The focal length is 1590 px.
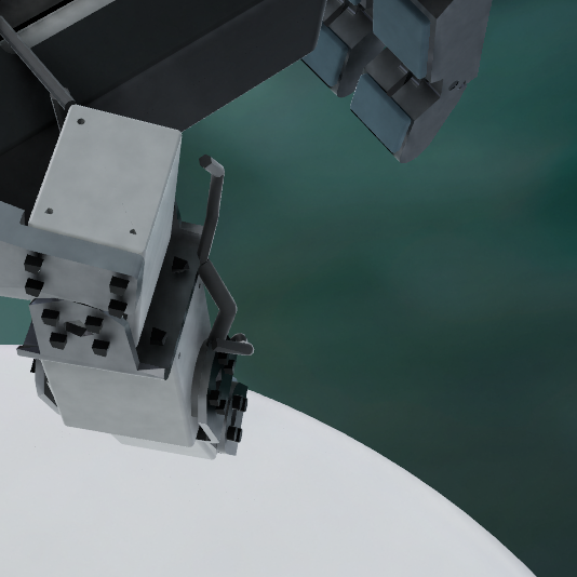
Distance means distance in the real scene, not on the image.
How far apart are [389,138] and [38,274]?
21.2cm

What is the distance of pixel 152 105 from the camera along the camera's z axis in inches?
13.74

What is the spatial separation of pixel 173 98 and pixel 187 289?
43mm

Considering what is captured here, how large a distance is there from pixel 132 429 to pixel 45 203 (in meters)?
0.09

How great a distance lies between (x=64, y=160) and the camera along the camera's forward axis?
0.31m

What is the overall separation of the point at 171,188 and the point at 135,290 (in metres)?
0.03

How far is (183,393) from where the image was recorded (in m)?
0.35

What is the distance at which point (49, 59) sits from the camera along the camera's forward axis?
0.33 metres

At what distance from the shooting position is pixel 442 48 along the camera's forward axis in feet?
1.49

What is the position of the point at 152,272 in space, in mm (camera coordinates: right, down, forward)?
(-28, -3, 326)

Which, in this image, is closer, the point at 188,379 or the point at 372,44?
the point at 188,379

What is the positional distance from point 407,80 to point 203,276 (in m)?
0.17

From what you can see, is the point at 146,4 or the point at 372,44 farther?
the point at 372,44

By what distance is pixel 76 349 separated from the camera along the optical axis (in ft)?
1.08

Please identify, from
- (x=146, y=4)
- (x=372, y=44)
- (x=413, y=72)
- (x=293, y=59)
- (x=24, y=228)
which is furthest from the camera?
(x=372, y=44)

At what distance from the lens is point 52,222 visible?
0.986 feet

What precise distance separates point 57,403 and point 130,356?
49mm

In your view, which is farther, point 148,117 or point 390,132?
point 390,132

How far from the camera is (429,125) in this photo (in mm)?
497

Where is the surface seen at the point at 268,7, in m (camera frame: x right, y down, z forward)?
(-0.004, -0.062, 0.353)

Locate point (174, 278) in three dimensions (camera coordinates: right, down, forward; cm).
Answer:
(-2.5, -0.2, 34.7)

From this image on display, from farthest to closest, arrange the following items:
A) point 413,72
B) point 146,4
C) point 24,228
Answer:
point 413,72
point 146,4
point 24,228

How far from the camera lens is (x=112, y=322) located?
31.6 centimetres
